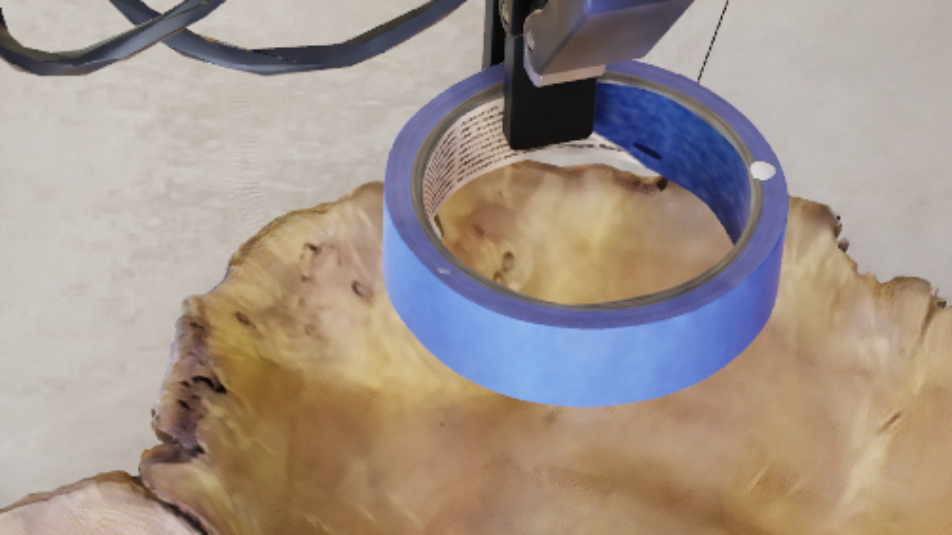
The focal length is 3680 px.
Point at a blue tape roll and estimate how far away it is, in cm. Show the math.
Pixel: (416, 277)
Opposite edges: (383, 234), (784, 234)
Apparent size = 784 - 383 = 401 px
Physical size ≈ 9.3 cm
Depth = focal length × physical size / apparent size = 3680 × 9.3 / 401 = 85.3 cm
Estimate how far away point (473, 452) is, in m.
0.913
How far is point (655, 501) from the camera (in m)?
0.910
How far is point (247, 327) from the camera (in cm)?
90.8
